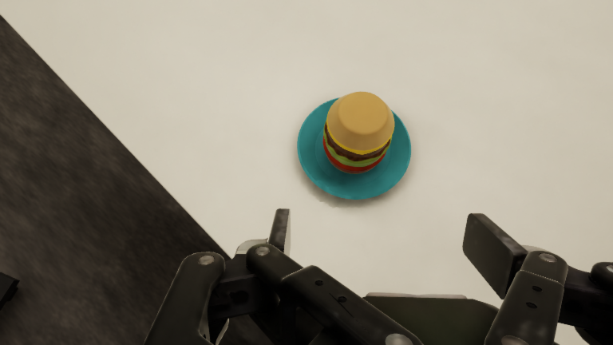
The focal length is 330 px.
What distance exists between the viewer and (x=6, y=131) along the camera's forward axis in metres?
1.22

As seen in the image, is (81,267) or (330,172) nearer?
(330,172)

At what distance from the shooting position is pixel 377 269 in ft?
0.82

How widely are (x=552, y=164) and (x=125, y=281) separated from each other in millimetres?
1125

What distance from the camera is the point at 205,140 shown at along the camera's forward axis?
0.29m

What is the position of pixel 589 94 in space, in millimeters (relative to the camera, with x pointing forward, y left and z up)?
(305, -264, 73)

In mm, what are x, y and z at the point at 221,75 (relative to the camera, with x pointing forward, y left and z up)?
(319, 83, 95)

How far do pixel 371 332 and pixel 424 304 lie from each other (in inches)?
1.05

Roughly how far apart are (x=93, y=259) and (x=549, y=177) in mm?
1203

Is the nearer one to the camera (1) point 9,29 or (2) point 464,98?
(2) point 464,98

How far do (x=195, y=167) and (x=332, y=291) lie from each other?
22.4 centimetres

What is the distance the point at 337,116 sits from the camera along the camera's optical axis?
230 millimetres

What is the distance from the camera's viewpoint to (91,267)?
1036 millimetres

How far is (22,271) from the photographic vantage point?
103.5cm

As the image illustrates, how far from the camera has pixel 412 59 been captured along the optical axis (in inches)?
12.70

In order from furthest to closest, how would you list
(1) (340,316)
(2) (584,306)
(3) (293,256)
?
(3) (293,256) > (2) (584,306) > (1) (340,316)

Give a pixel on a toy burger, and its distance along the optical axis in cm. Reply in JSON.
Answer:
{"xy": [353, 142], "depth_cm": 22.8}

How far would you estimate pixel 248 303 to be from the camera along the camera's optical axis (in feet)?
0.37
